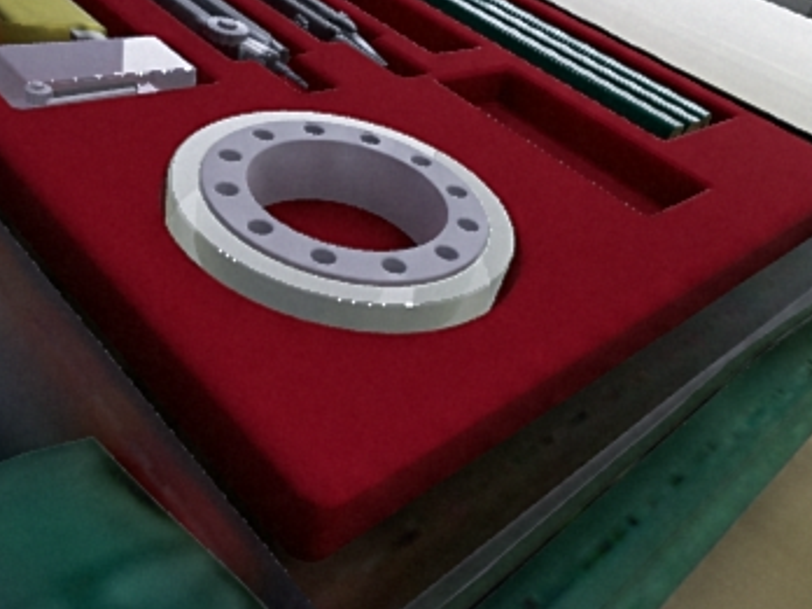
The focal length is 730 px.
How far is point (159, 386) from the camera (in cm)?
7.7
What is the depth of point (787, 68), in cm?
27.3
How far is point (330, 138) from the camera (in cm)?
10.2
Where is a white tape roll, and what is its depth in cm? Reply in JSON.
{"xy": [365, 173], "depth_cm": 10.5}
